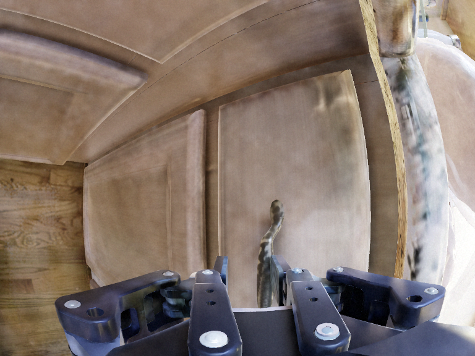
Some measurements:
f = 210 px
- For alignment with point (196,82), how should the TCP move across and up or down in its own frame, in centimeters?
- Move the gripper 5.0 centimeters to the left and 16.7 centimeters up.
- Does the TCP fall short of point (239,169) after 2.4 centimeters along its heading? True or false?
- true
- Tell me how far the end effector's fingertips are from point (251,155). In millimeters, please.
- 92 millimeters, roughly.
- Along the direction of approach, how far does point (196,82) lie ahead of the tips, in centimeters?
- Point (196,82) is 4.9 centimeters ahead.
